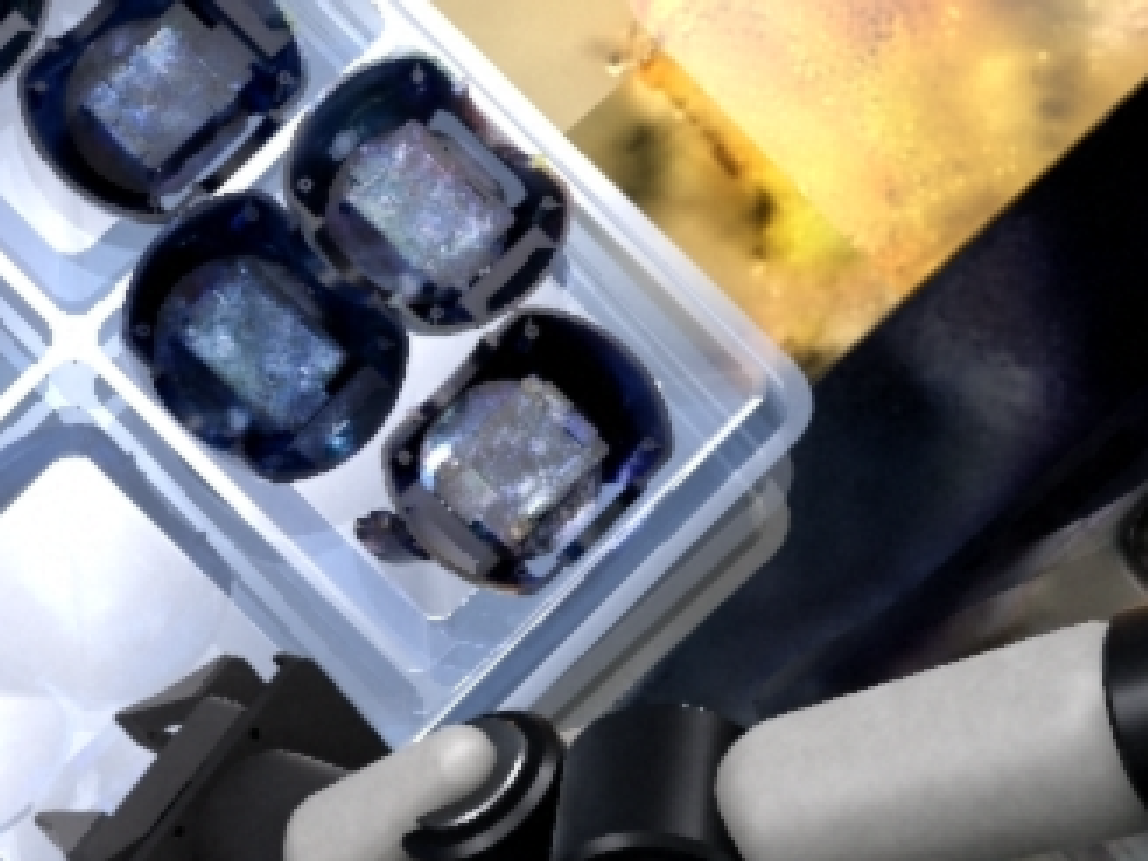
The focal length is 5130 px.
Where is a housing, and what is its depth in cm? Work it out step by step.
Location: (393, 183)
Endpoints: (318, 98), (528, 298)
Size in the image = √((528 - 318)² + (298 - 98)²) = 290 px
Physical size ≈ 10.4 cm
Distance from the camera = focal length · physical size / size in the image = 5130 · 10.4 / 290 = 184.0 cm
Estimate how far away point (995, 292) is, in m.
2.769
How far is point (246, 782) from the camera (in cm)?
158.8
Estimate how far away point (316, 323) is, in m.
1.812
